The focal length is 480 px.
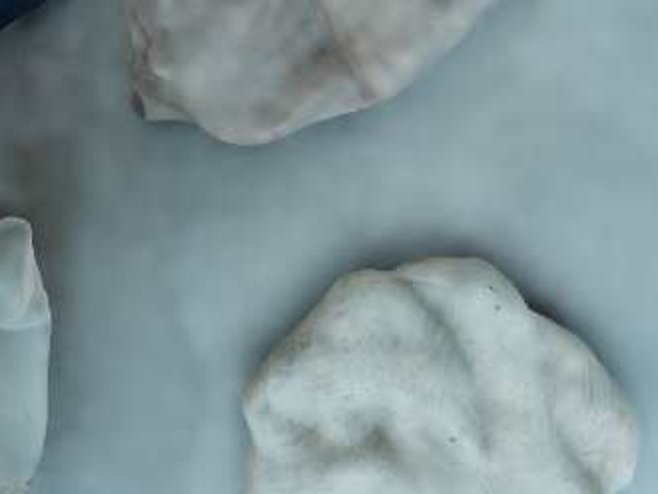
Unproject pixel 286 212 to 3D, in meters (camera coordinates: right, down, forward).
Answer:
(-0.019, -0.015, 0.209)

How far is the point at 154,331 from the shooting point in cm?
21.1

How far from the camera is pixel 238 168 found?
21.3 centimetres

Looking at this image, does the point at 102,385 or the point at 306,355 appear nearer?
the point at 306,355

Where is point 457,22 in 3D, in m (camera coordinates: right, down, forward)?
(0.044, -0.087, 0.165)

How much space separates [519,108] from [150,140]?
0.172 m

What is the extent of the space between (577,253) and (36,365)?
0.234m

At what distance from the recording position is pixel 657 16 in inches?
7.78

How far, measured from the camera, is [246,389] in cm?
18.2

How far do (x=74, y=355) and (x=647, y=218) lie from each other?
28.6cm

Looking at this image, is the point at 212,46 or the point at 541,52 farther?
the point at 541,52

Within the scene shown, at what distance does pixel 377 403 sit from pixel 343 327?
0.108ft

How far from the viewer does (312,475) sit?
168 millimetres

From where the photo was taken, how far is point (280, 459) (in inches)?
6.87

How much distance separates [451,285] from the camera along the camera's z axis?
17.2 cm

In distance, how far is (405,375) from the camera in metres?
0.164

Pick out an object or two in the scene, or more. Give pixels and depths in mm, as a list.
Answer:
- white cloth [459,397]: 162 mm

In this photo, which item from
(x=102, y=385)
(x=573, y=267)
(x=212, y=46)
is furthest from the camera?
(x=102, y=385)
